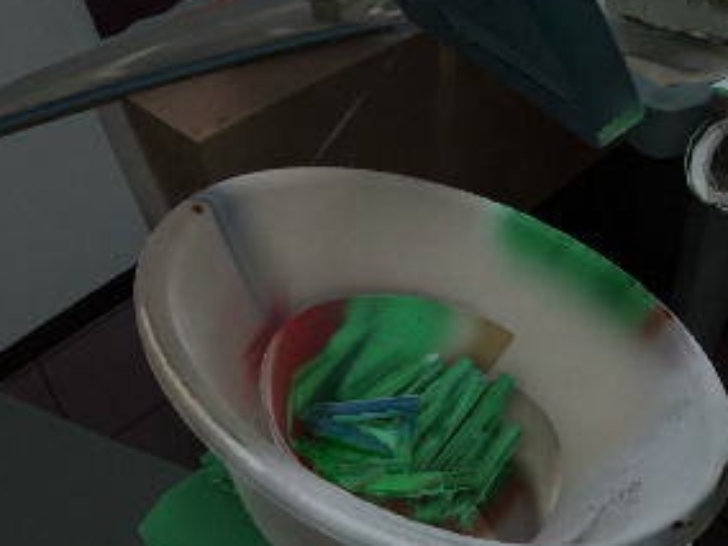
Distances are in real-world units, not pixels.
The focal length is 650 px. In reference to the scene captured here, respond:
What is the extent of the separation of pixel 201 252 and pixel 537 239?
204mm

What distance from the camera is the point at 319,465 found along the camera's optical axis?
1.077 ft

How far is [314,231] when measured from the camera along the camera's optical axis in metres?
0.371

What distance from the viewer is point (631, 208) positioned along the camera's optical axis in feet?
3.777

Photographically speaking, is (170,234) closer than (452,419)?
Yes

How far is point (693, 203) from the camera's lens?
960mm

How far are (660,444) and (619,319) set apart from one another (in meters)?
0.088

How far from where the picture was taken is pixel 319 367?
0.368 meters

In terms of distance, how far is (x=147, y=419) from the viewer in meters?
1.577

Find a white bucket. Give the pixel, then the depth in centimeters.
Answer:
(321, 452), 33.7 centimeters

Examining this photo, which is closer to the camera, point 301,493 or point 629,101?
point 301,493

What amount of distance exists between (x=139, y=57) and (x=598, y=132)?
596 millimetres

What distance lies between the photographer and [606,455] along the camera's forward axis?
1.030 ft

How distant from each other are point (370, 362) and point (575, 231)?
0.748 metres

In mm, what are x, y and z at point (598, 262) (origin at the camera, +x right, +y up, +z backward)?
(139, 6, -368)

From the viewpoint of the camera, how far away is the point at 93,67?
30.44 inches

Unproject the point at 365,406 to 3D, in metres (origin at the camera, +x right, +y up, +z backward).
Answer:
(0.001, -0.074, -0.357)

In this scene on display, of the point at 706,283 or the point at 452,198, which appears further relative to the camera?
the point at 706,283
